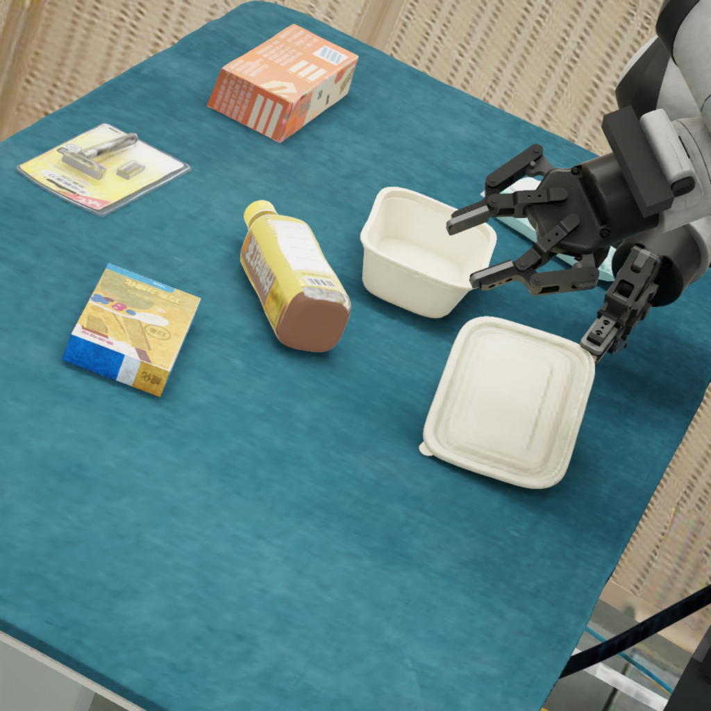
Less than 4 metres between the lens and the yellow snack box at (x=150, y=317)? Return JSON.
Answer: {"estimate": true}
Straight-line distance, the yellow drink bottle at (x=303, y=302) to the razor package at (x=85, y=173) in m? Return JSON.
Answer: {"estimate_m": 0.30}
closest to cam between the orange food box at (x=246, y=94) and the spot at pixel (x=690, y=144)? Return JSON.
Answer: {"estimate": "spot at pixel (x=690, y=144)"}
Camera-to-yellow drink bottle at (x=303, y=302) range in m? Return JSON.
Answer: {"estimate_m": 2.08}
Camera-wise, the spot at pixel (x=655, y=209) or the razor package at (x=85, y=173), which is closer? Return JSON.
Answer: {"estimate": "spot at pixel (x=655, y=209)"}
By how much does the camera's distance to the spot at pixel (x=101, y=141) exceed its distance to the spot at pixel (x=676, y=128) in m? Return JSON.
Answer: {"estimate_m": 0.34}
